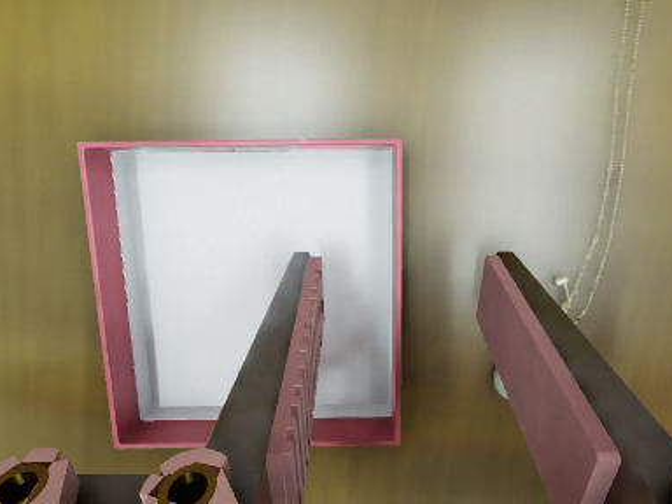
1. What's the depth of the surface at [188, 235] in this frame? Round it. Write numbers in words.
Thirteen centimetres
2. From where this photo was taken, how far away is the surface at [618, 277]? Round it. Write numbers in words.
Thirteen centimetres
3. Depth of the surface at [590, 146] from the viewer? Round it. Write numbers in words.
Twelve centimetres
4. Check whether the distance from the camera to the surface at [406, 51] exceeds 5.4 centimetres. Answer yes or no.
Yes
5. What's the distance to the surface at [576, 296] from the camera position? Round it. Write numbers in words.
Thirteen centimetres
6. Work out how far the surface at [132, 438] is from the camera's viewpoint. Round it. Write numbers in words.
Thirteen centimetres
